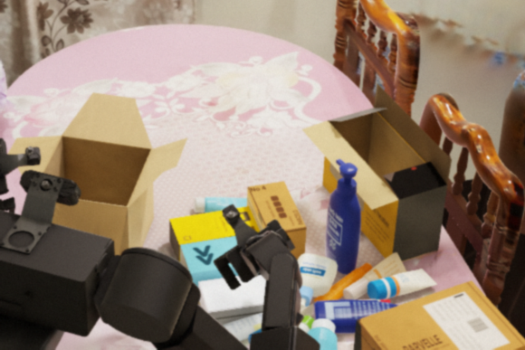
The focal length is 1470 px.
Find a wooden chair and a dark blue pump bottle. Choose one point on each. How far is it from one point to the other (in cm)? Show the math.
Wooden chair: at (512, 204), depth ≈ 294.5 cm
Dark blue pump bottle: at (347, 253), depth ≈ 298.2 cm
Gap in the image plane ≈ 34.5 cm
Depth gap = 298.2 - 294.5 = 3.7 cm
Straight-line distance = √(gap in the image plane² + depth gap²) = √(34.5² + 3.7²) = 34.7 cm
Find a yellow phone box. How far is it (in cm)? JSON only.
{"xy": [205, 229], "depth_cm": 303.0}
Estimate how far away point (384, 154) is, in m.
3.21
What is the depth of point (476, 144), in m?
3.04
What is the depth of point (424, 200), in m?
2.99
